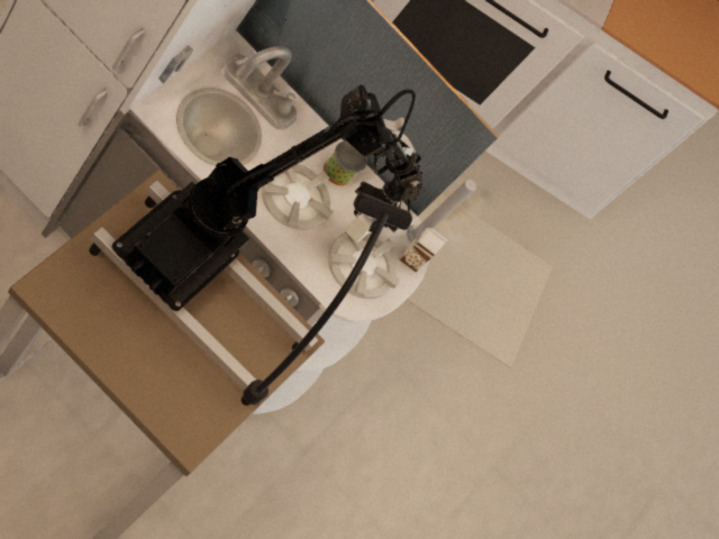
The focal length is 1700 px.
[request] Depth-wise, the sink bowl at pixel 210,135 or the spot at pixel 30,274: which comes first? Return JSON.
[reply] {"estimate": "spot at pixel 30,274"}
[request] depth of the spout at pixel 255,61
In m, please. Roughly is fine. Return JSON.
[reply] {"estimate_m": 2.9}
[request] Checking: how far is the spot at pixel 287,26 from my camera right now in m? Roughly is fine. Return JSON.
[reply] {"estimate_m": 3.1}
